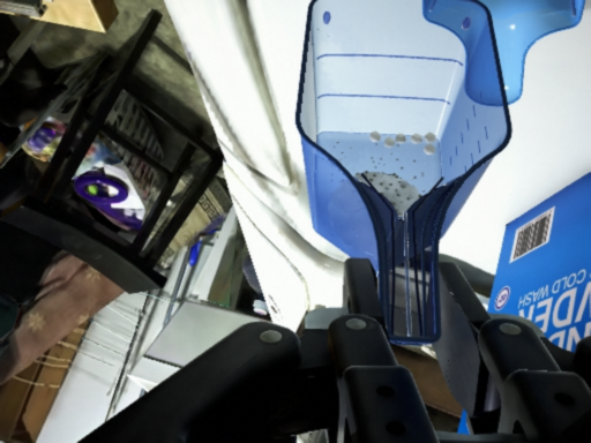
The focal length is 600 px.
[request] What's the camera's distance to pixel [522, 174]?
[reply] It's roughly 38.2 centimeters from the lens.
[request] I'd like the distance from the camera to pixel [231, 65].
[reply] Roughly 42.1 centimeters from the viewpoint.
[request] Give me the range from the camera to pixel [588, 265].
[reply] 31.6 centimeters from the camera.
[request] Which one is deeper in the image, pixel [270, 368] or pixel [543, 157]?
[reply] That would be pixel [543, 157].
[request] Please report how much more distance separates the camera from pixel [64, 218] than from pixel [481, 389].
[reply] That's about 147.0 centimeters.
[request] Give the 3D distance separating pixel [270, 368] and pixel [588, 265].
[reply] Close to 25.9 centimeters.
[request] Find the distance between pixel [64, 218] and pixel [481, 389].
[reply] Roughly 161.3 centimeters.
